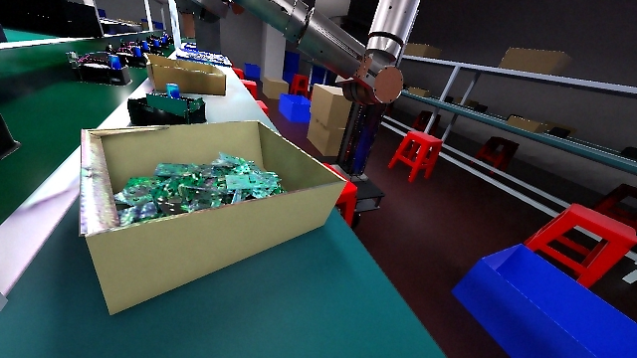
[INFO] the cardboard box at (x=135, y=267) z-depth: 0.15 metres
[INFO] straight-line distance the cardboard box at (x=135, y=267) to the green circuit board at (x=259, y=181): 0.13 metres
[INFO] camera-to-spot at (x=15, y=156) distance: 0.28 metres
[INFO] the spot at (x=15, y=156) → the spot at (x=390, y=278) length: 1.31 metres
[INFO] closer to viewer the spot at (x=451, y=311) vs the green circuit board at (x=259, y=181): the green circuit board at (x=259, y=181)
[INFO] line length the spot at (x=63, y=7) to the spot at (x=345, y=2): 1.52 metres
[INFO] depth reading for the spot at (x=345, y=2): 0.66 metres
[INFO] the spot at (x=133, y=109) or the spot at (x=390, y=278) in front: the spot at (x=133, y=109)
